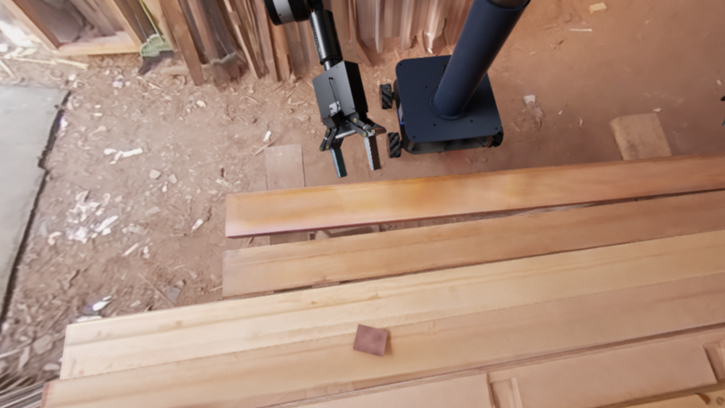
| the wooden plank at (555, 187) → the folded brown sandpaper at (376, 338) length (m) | 0.57 |
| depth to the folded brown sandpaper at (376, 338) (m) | 0.57 |
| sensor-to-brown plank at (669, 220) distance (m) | 0.65 |
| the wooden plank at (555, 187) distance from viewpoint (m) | 0.66 |
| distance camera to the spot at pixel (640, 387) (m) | 0.57 |
